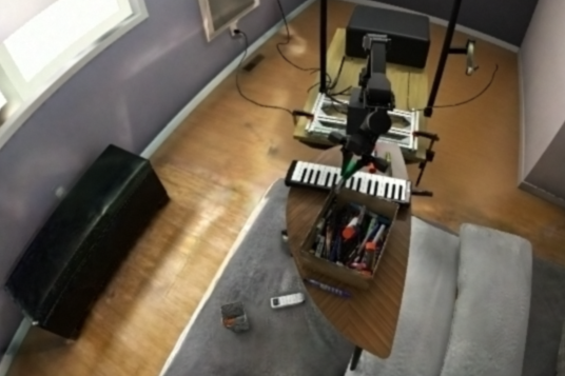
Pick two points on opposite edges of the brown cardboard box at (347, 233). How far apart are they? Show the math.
True size ≈ 25.5 cm
Opposite edges: (330, 276), (364, 192)
Apparent size = √((364 − 330)² + (276 − 192)²) = 91 px
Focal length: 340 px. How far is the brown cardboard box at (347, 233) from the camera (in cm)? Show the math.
Depth = focal length × true size ÷ apparent size = 340 × 25.5 ÷ 91 = 95.3 cm
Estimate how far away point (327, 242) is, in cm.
91.2
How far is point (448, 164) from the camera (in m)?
2.38
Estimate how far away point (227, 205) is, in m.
2.21
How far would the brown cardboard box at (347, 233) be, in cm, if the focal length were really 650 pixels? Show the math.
Depth = focal length × true size ÷ apparent size = 650 × 25.5 ÷ 91 = 182.1 cm
